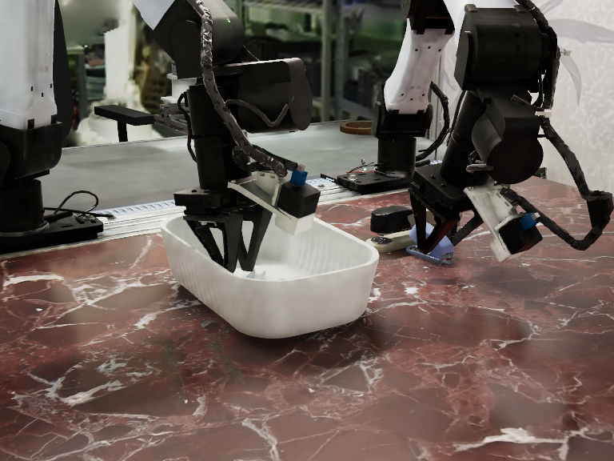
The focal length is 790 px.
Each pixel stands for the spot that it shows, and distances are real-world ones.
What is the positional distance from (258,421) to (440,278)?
0.365 metres

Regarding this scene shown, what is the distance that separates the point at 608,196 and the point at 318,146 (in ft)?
2.992

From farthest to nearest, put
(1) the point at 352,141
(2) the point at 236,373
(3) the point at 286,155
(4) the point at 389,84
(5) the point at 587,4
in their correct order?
(1) the point at 352,141
(3) the point at 286,155
(5) the point at 587,4
(4) the point at 389,84
(2) the point at 236,373

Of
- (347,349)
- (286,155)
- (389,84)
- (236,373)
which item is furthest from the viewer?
(286,155)

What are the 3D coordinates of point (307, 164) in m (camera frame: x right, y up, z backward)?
(0.001, 0.120, -1.446)

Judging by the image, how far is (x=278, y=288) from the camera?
0.707 metres

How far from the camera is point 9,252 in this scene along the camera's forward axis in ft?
3.188

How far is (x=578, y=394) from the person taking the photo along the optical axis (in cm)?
65.5

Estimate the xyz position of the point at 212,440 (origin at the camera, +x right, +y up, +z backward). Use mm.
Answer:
(-69, -153, -581)

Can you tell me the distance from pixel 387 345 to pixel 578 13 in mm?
872

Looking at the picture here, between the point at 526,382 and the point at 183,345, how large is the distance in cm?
30.6

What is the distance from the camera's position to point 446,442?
583 mm

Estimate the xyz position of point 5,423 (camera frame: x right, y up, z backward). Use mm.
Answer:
(-227, -145, -599)

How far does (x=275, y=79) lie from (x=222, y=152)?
9.6cm

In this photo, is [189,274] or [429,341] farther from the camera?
[189,274]

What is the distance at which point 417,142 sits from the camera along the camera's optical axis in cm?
165.6

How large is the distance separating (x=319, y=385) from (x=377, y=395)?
5.0 cm

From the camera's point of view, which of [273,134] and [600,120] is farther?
[273,134]

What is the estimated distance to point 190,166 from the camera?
4.638 feet

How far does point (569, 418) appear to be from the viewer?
61.8cm

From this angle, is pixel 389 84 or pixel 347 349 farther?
pixel 389 84

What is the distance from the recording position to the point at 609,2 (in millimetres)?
1302

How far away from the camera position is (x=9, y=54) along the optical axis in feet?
2.945
